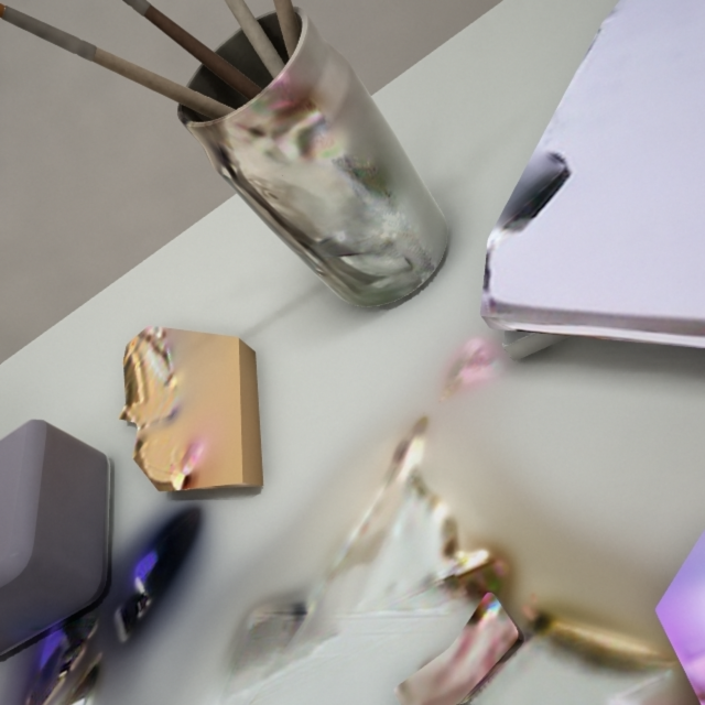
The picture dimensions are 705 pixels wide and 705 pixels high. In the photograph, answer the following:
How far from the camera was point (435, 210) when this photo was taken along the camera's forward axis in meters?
0.307

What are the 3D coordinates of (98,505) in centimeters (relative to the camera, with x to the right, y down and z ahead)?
(-12.3, 7.4, 33.6)

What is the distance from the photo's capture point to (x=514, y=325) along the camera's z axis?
236mm

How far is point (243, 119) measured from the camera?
0.780 ft

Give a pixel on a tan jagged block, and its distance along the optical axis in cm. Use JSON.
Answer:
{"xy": [192, 409], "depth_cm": 33.5}

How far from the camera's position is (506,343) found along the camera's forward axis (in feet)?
0.831

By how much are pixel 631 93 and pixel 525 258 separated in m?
0.078

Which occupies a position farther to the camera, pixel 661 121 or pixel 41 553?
pixel 41 553

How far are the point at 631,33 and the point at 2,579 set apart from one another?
0.336 m

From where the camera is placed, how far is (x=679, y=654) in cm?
15.4

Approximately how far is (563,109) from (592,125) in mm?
17

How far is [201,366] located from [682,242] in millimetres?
227

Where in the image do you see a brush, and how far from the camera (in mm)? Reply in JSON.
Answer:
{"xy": [231, 74], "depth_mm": 272}

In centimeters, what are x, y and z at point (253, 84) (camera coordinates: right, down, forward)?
(-3.9, -10.7, 27.6)

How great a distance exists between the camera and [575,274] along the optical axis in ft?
0.752

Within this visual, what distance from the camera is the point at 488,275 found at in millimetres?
247

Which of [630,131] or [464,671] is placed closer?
[464,671]

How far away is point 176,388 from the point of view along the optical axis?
0.354m

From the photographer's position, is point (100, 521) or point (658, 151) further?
point (100, 521)
